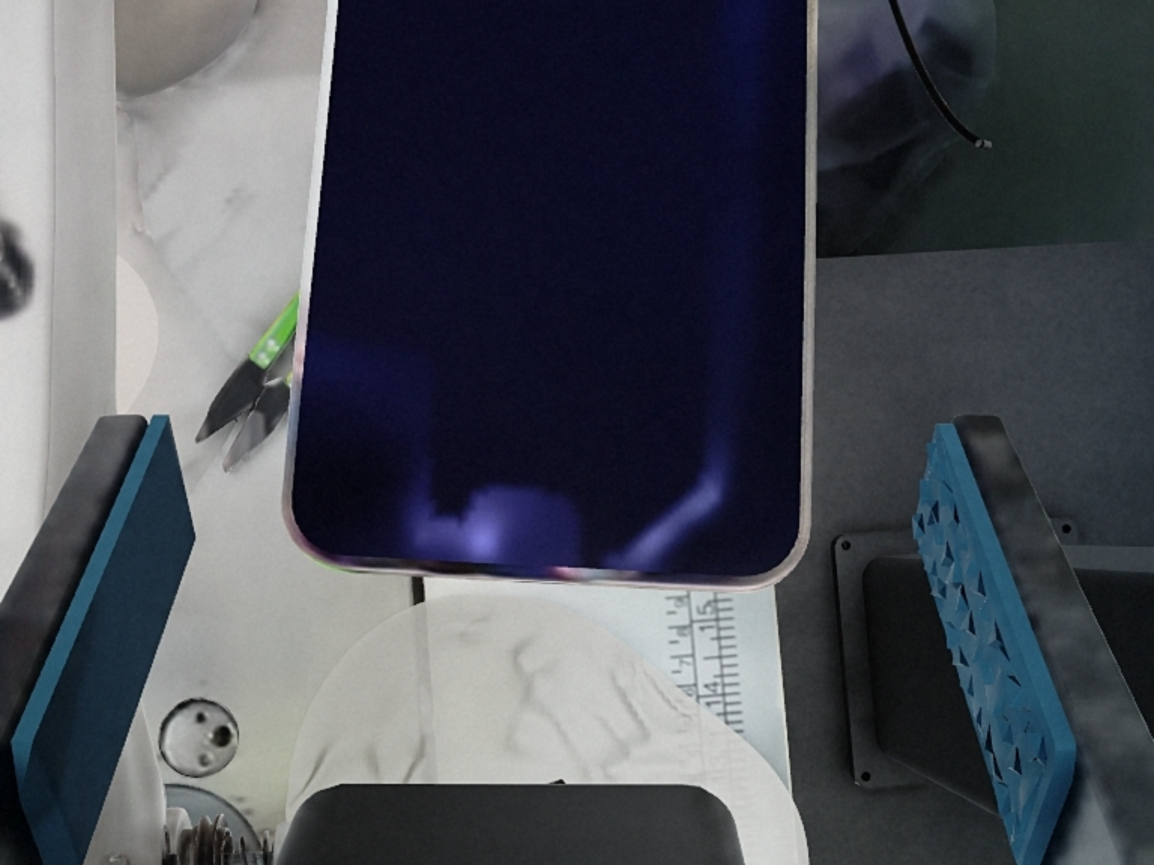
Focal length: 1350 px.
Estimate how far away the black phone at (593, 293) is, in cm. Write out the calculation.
True span ≈ 7.6 cm
Endpoints: (300, 288), (814, 297)
Span in pixels = √((814 − 300)² + (297 − 288)²) = 514 px
Depth = focal length × true span ÷ span in pixels = 1350 × 7.6 ÷ 514 = 20.0 cm
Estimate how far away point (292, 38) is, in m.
0.465
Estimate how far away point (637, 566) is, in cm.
19.3
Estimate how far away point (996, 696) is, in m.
0.142
